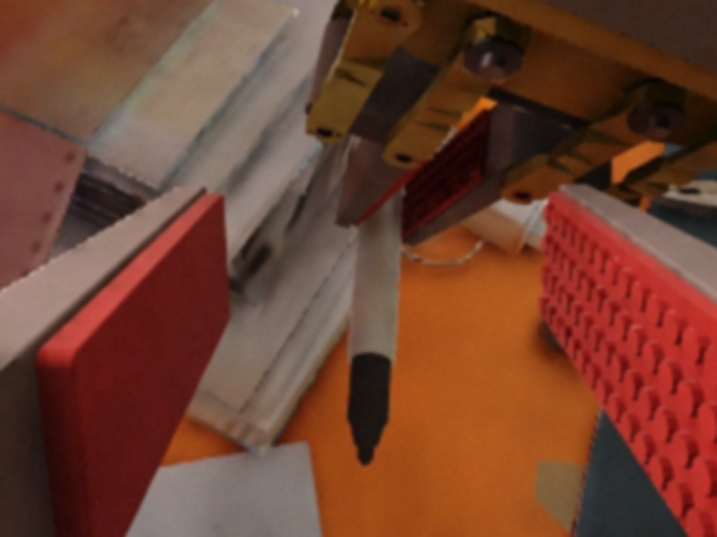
The depth of the marker located at (372, 403) is 176 mm.
The depth of the red handled pliers located at (689, 201) is 373 mm.
The depth of point (130, 467) is 66 mm.
The depth of point (47, 181) is 270 mm.
The depth of point (682, 494) is 62 mm.
The depth of point (269, 274) is 334 mm.
Between point (322, 93) and point (309, 291), the object deeper in the scene is point (309, 291).
